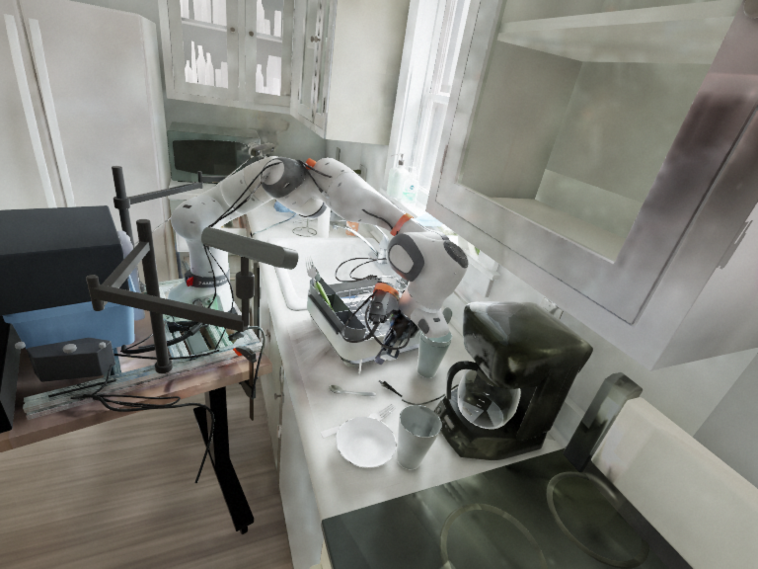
Determine the distance from the small white bowl near (373, 439) to the coffee jug near (502, 402). In centimeters, please.
About 30.9 cm.
7.5 cm wide hole, the small white bowl near (373, 439) pass or not
Return a boolean.
false
Which sits in front relative to the camera, the black coffee maker near (519, 342) or the small white bowl near (373, 439)?
The black coffee maker is closer to the camera.
